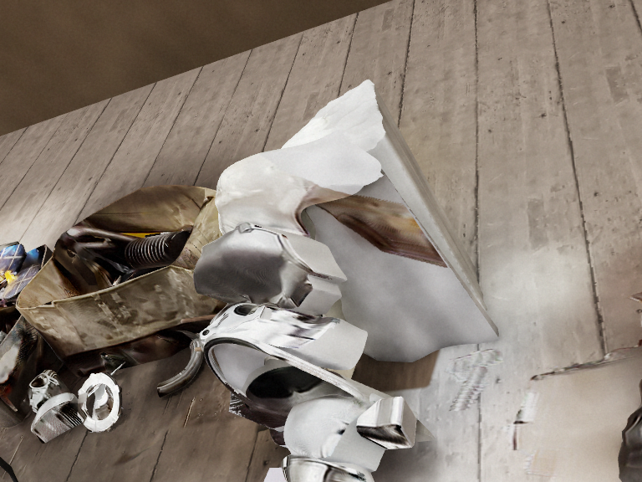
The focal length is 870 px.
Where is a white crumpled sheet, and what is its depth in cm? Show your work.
Position in the image: (306, 171)
Opposite edges: (218, 215), (381, 166)
Size in the image = sqrt((381 - 218)**2 + (215 - 166)**2) = 170 px
Physical size ~ 23.4 cm
Distance = focal length * physical size / size in the image = 870 * 23.4 / 170 = 119.8 cm
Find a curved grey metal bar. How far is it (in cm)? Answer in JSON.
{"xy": [176, 381], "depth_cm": 147.3}
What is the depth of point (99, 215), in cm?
169.8
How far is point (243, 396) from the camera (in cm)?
120.0
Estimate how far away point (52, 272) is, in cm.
164.1
